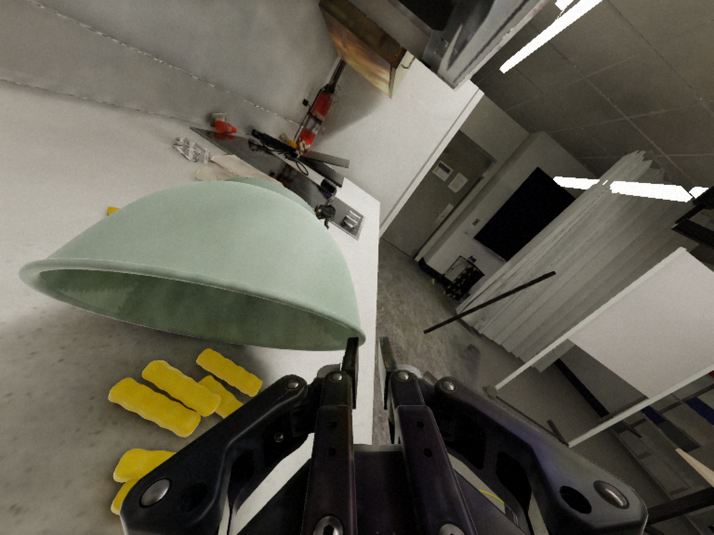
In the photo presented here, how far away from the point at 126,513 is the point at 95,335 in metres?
0.163

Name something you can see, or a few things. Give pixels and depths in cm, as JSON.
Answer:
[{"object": "green bowl", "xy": [225, 236], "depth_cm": 9.0}, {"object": "extinguisher", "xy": [323, 102], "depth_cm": 118.0}]

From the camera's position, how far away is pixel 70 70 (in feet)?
1.224

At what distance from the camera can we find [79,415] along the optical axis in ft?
0.428

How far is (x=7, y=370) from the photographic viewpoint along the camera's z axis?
12.8 centimetres

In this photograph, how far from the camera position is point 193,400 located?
0.496 feet

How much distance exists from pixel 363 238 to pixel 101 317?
0.590m

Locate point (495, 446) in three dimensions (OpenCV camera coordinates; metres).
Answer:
(0.047, 0.060, 0.080)

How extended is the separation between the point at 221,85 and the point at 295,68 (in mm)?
430

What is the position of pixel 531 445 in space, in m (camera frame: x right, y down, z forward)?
(0.053, 0.054, 0.072)

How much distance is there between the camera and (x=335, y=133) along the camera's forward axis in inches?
60.08

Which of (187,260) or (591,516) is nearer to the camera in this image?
(591,516)

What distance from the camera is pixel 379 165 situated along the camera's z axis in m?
1.577

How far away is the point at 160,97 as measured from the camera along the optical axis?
0.526 m

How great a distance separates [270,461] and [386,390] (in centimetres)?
5.5

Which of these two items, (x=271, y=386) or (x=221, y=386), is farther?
(x=221, y=386)

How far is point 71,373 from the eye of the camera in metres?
0.141

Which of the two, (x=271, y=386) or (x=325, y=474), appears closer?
(x=325, y=474)
